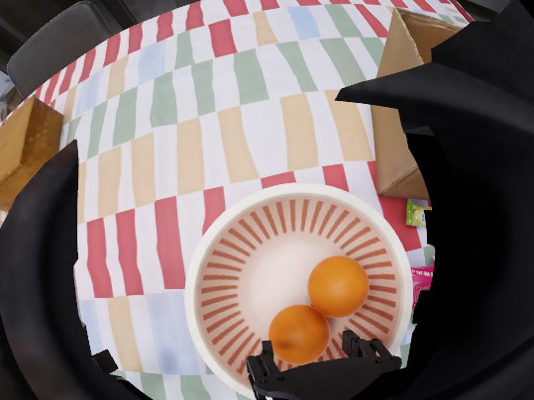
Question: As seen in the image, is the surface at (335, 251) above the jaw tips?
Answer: Yes.

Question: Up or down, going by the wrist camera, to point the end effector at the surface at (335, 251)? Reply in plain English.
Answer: In the camera picture, the jaws need to travel toward the surface at (335, 251) by going up.

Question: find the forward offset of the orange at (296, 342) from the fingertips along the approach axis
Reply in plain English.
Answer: Depth-wise, along the approach, the orange at (296, 342) lies in front of the fingers by 1.1 cm.

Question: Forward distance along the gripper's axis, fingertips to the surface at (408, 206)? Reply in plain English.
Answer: In the gripper's forward direction, the gap from the tips to the surface at (408, 206) measures 5.3 cm.

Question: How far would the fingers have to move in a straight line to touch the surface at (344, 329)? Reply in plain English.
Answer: Distance from the fingertips to the surface at (344, 329): 7.7 cm.

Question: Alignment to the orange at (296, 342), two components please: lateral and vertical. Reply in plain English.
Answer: Aligning the claw with the orange at (296, 342) in the gripper's frame takes 0.8 cm left and 0.0 cm up.

